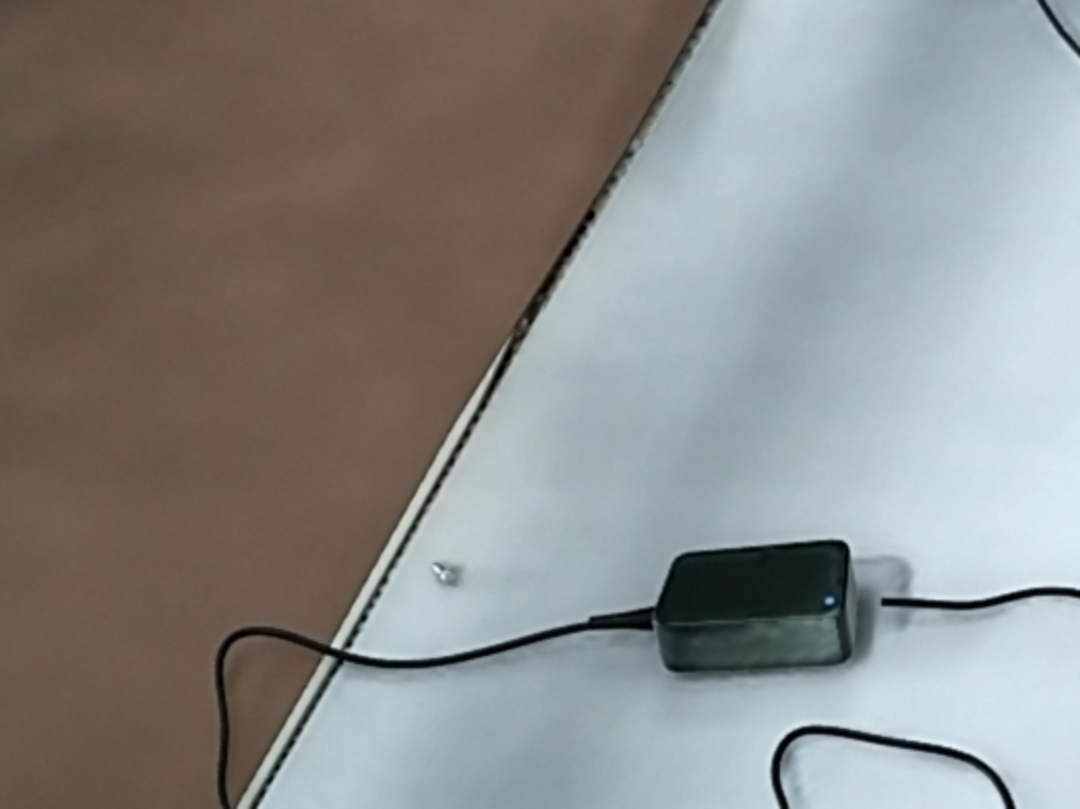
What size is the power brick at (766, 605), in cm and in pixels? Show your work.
Real size: about 9.0 cm
Opposite edges: (654, 611), (856, 601)
Size in pixels = sqrt((856 - 654)^2 + (611 - 601)^2) = 202 px
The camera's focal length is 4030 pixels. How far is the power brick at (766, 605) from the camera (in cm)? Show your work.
Distance = focal length * real size / size in pixels = 4030 * 9.0 / 202 = 179.6 cm
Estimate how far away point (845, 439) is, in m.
1.924
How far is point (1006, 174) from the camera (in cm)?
207.7
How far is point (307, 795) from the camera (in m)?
1.776
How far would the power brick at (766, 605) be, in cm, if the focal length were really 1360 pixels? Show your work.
Distance = focal length * real size / size in pixels = 1360 * 9.0 / 202 = 60.6 cm
